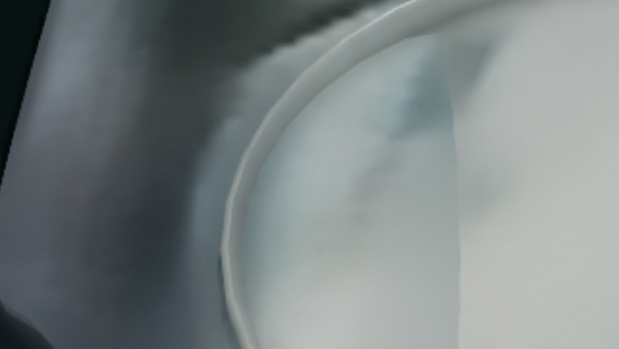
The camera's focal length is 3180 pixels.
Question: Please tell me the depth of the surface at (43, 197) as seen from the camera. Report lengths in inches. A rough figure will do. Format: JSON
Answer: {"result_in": 34}

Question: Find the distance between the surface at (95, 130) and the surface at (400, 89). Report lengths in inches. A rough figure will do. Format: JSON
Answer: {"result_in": 3}

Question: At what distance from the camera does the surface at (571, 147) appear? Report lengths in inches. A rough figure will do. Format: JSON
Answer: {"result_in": 34}

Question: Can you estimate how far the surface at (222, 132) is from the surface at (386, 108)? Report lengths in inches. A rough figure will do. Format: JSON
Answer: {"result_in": 2}

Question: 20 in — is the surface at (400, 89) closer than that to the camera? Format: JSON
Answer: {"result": false}

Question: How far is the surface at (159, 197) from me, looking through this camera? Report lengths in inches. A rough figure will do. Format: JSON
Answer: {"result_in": 34}

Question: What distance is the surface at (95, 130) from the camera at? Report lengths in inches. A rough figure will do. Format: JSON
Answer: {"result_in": 34}

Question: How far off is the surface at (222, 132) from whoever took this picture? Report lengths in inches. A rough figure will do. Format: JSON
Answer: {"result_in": 35}

